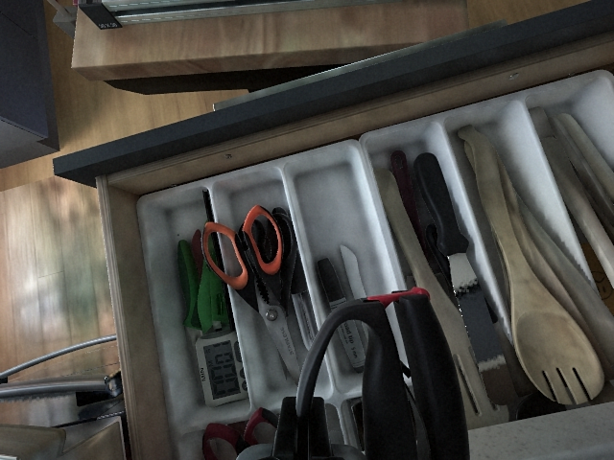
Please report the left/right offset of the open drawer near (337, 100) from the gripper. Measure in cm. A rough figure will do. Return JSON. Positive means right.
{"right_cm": 3}
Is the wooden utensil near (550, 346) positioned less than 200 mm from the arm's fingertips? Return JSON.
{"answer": false}
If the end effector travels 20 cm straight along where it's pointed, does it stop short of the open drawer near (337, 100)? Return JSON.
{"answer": false}
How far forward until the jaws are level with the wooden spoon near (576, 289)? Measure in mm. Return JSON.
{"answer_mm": 144}
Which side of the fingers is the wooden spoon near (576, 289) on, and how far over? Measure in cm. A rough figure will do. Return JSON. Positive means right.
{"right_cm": 28}
